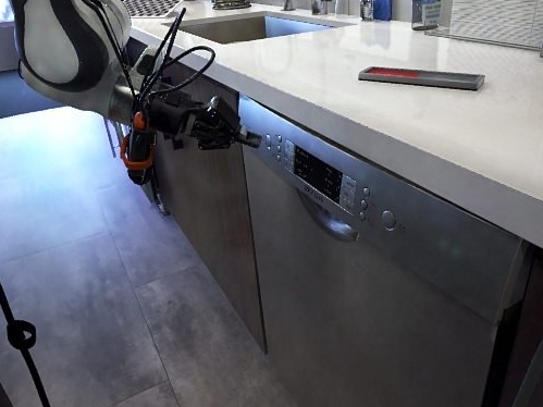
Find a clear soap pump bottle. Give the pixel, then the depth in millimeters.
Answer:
(352,9), 1274 millimeters

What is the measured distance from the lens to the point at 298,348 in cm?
94.1

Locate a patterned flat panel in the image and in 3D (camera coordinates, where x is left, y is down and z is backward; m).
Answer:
(163, 0), at (0.421, -0.795, -1.712)

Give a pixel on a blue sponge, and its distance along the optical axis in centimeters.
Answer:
[384,15], 119.4 centimeters

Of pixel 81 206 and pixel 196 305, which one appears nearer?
pixel 196 305

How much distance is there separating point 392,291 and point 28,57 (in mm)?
519

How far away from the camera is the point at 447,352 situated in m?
0.491

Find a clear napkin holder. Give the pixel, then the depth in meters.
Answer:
[471,12], 0.853 meters

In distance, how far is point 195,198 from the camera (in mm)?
1408

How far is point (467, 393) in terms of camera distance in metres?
0.483

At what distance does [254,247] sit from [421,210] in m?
0.617

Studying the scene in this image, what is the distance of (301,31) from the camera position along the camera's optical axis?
144.9 cm

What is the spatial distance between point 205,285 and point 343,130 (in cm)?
118.4

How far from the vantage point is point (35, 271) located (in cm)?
177.0

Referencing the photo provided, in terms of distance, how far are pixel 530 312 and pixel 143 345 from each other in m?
1.226

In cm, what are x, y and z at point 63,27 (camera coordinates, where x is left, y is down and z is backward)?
(23.5, -19.9, -50.1)

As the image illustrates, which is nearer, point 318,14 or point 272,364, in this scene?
point 272,364

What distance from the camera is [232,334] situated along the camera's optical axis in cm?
139.6

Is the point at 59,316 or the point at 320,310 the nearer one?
the point at 320,310

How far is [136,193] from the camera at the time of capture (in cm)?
229.2

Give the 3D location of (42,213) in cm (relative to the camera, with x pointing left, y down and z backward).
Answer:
(110.1, 4.8, -217.6)
